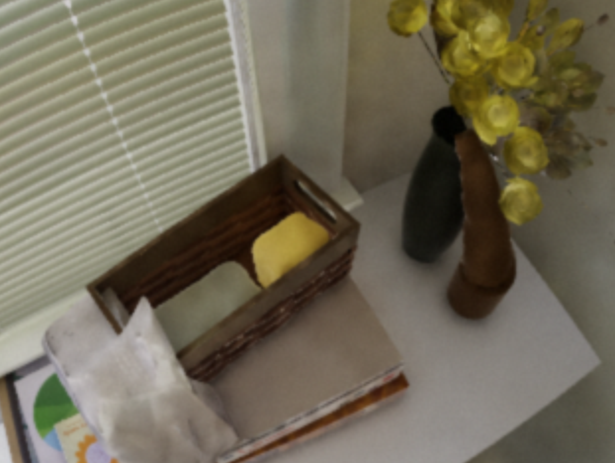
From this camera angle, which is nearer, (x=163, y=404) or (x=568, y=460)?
(x=163, y=404)

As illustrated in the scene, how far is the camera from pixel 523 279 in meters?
0.824

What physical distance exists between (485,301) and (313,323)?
0.827 ft

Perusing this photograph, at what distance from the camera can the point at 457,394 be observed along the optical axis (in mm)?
720

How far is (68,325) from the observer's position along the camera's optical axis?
55.1cm

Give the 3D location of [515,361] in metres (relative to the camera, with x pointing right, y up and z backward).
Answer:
(0.323, -0.190, -0.747)

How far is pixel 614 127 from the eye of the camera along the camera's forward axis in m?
0.569

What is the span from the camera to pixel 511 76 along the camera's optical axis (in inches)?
19.34

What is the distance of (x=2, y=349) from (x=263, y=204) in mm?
447

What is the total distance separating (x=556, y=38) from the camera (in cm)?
50.2

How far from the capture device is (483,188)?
0.595 meters

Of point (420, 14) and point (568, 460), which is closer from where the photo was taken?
point (420, 14)

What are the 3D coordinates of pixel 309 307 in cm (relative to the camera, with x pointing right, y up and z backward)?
(0.3, -9.8, -67.3)

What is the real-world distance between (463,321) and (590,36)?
45.5 centimetres

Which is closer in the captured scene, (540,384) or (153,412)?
(153,412)

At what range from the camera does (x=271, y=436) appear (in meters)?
0.607

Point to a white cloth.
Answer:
[173,432]

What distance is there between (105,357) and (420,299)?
0.491 meters
